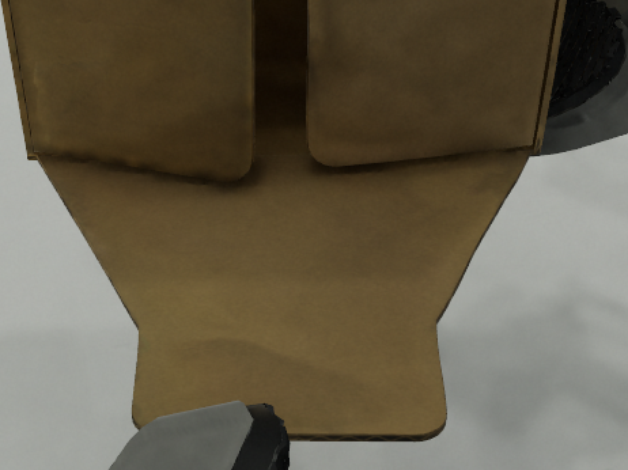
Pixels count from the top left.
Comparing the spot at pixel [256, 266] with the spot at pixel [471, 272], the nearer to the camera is the spot at pixel [256, 266].
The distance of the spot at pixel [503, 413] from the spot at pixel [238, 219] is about 166 mm.
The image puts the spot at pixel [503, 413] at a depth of 306 mm.
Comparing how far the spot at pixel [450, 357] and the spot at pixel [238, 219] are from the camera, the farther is the spot at pixel [450, 357].
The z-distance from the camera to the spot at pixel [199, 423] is 83 mm.
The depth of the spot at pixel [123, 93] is 162 mm.
